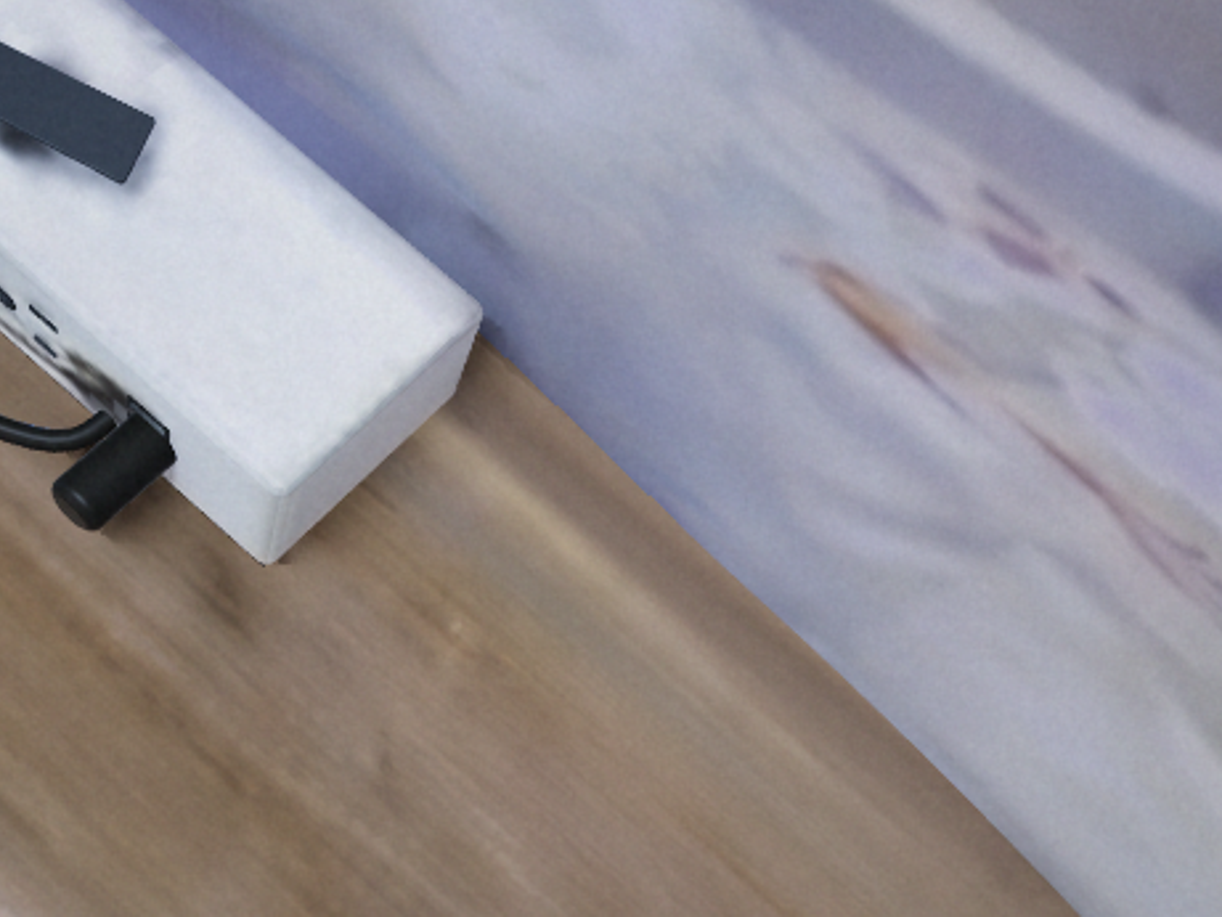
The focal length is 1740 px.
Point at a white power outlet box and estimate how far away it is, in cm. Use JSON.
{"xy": [324, 343], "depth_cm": 39.8}
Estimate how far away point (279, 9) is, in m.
0.419
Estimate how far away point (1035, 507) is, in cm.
34.3
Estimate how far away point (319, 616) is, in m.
0.420
